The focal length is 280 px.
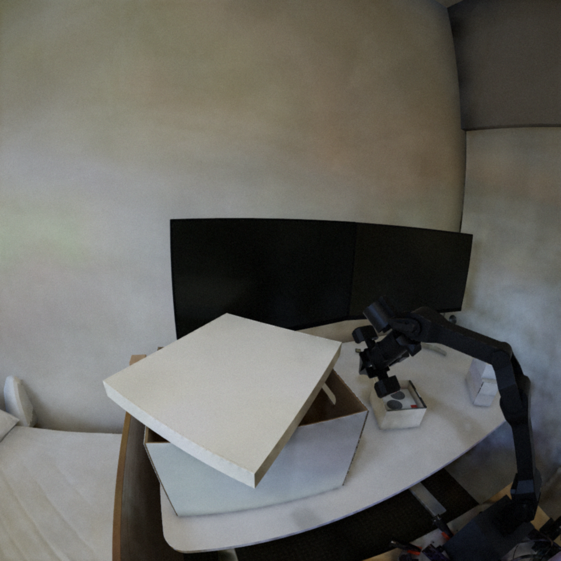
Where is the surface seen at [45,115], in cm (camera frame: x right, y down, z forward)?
(-82.6, -57.8, 59.5)

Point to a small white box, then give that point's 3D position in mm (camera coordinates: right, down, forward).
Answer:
(479,397), at (699, 412, 739)

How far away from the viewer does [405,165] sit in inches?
43.12

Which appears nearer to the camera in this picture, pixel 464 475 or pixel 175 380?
pixel 175 380

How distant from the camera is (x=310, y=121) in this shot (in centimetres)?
91.5

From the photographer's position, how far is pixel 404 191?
1131 mm

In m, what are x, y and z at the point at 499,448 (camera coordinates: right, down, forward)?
(1.194, 0.919, 0.973)

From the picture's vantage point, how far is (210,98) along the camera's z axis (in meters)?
0.784

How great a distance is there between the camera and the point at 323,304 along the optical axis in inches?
37.02

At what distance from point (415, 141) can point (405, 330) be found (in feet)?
3.359

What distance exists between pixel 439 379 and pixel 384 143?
3.299ft

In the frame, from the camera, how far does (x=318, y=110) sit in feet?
2.983

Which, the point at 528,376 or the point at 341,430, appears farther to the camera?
the point at 528,376

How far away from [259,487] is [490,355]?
0.496 m

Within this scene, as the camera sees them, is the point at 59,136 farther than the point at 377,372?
Yes

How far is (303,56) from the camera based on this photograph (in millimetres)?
821

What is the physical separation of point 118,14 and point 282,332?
1.265 metres

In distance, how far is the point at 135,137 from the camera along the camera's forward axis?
748 millimetres
